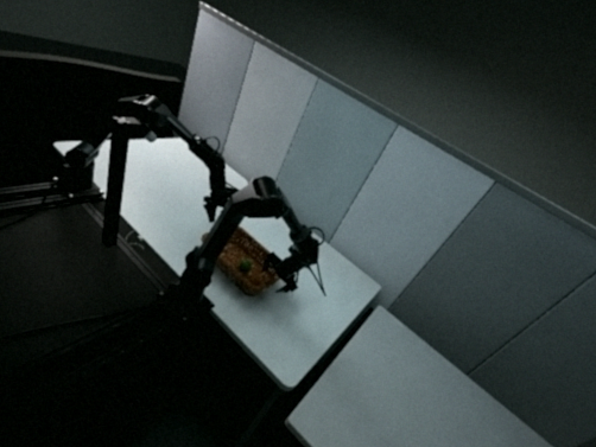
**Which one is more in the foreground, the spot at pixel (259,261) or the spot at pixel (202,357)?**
The spot at pixel (259,261).

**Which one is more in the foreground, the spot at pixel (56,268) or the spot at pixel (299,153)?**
The spot at pixel (56,268).

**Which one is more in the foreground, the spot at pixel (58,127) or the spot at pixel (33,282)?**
The spot at pixel (33,282).

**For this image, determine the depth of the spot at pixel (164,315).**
Around 1.74 m.

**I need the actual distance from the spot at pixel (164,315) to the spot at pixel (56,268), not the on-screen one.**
Around 0.95 m.

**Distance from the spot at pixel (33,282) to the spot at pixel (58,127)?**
Around 1.13 m.

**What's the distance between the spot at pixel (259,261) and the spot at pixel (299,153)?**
Around 0.59 m.

